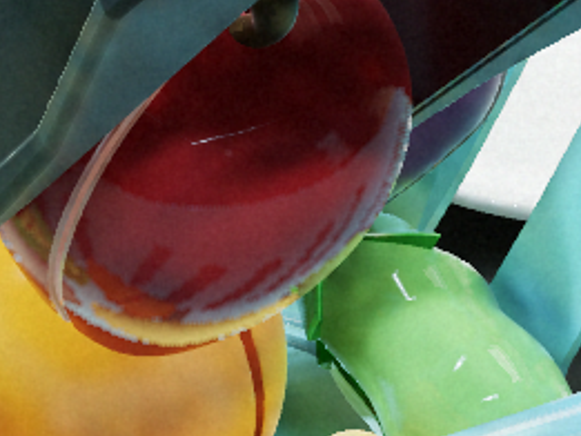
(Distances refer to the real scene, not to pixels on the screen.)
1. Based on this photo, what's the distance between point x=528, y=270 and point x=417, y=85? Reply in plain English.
approx 134 millimeters
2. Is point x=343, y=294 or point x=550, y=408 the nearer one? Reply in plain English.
Pretty sure it's point x=550, y=408.
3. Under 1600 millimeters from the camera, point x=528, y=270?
yes
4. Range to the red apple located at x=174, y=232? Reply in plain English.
Its depth is about 673 millimeters.
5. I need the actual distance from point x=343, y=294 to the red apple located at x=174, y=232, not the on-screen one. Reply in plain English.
Approximately 150 millimeters.
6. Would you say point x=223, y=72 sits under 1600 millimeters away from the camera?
yes
